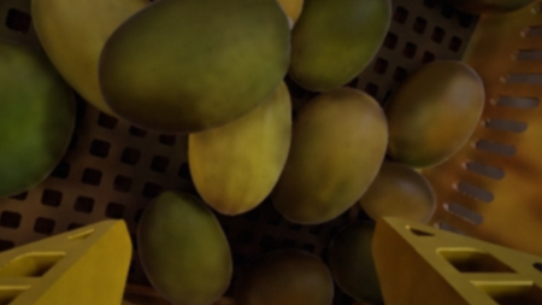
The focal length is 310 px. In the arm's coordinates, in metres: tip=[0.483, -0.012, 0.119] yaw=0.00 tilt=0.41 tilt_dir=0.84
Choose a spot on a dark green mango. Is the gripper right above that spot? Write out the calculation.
Dark green mango: pixel (174, 59)
Spot straight below the gripper: (214, 162)
Offset right in the image ≈ -0.018 m
Offset up in the image ≈ 0.051 m
Image right, in the arm's axes = (cos(yaw), sin(yaw)) = (cos(0.00), sin(0.00)) = (1.000, 0.000)
Image up, in the arm's axes = (-sin(yaw), cos(yaw)) = (0.000, 1.000)
Move = offset right * image right + offset up * image up = -0.018 * (1.000, 0.000) + 0.051 * (0.000, 1.000) = (-0.018, 0.051) m
Goal = tip + move = (0.483, -0.012) + (-0.018, 0.051) = (0.465, 0.039) m
Length of the move = sqrt((-0.018)^2 + 0.051^2) = 0.054 m
Lined up (within 0.02 m)? 0.054 >= 0.02, so no
